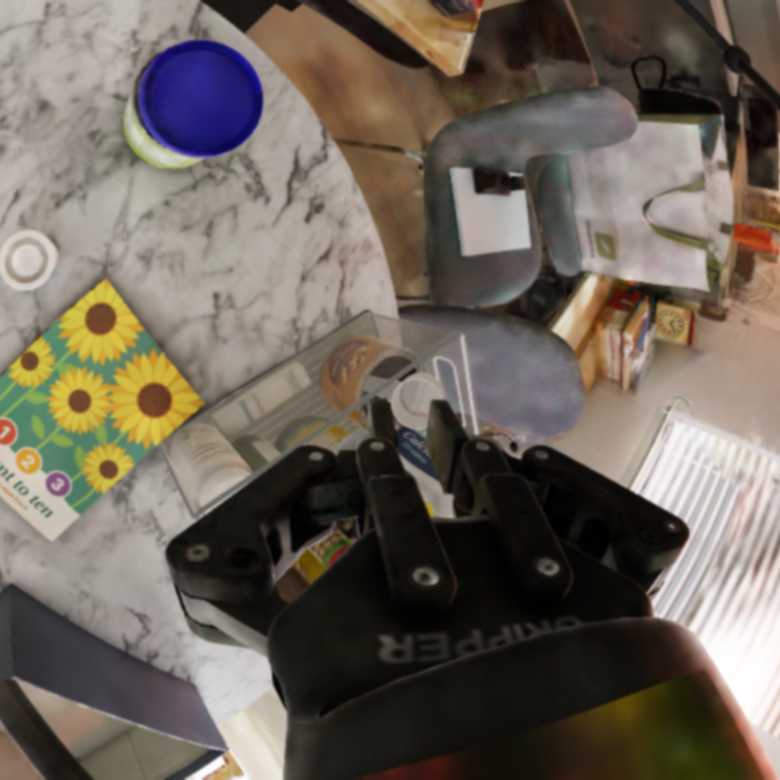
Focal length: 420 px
Q: Up or down in the image to point at the blue lid seen at (217, 114)?
A: up
Q: I need the offset from my fingertips to point (280, 119) along my own left/right, up/down and forward/back axes. [m]
A: 0.075 left, 0.173 up, 0.228 forward
Q: I'd like the distance from the camera to the blue lid seen at (217, 114). [m] Number only.
A: 0.232
